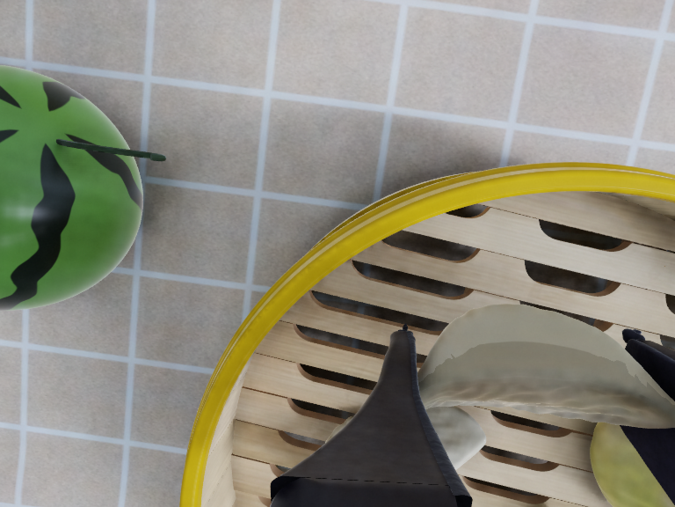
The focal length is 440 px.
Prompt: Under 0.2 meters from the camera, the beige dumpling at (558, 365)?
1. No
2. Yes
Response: 2.

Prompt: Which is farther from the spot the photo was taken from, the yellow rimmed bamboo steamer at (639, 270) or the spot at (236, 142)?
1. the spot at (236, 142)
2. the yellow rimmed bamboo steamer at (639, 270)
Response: 1.

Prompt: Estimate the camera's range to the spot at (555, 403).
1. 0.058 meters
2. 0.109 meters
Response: 2.

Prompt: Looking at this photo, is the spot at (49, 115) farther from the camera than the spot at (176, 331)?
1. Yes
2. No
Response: 2.

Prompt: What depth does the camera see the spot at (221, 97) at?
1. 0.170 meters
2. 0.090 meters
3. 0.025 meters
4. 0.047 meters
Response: 1.

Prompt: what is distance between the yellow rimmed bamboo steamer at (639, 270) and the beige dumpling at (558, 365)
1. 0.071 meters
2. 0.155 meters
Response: 1.

